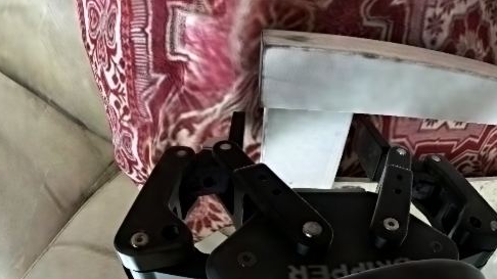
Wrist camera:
Input: How far does the arm still need to advance before the fingertips are even with the point at x=38, y=244 in cm?
Output: Approximately 3.5 cm.
Input: Please report the left/right offset of the point at x=36, y=197 from the gripper. Report lengths in cm.
Output: Left by 36.3 cm.
Input: The point at x=38, y=244: does the gripper go up or down in its camera picture to point straight at it?
Output: Down.
Input: Tell me how far into the scene the point at x=36, y=197 sits, measured from the camera. Report lengths in cm.
Output: Approximately 33.5 cm.
Input: How far in the gripper's pointing direction does the point at x=95, y=76 lie beyond the fingertips in cm?
Output: Approximately 3.0 cm.
